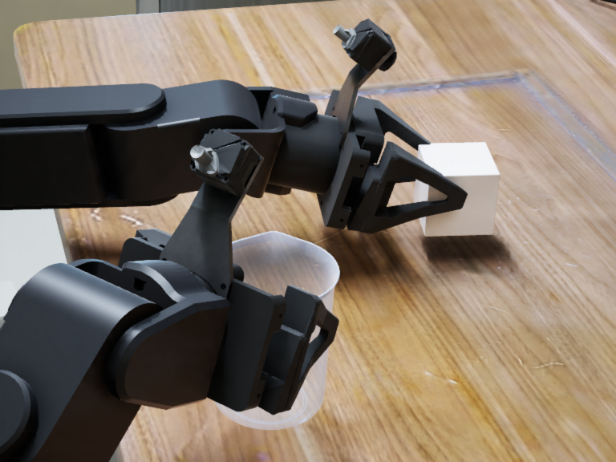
What's the straight distance from the small white box near <466, 168> over to the point at <18, 127>, in centimetres? Leave out the unit.
=> 32.2
Compute the depth of the point at <545, 283> in camera coordinates. I need it in centimetres. Leave out the unit.
=> 108.4
Give me the depth of the small white box near <466, 168>. I need it in centimetres. Leave out the unit.
=> 107.3
Who's closer to the camera, the point at <576, 455> or the point at <231, 152>?
=> point at <231, 152>
how far is the point at <231, 152> from the point at <545, 283> in real life
I need it in centimetres. Leave out the unit.
=> 39.6
Distance of the point at <18, 127> from the lens, in centimetres? Leave out the unit.
=> 103.0
how far away is the point at <470, 2> from the camera in this shot
I need it in centimetres. Leave out the unit.
=> 155.5
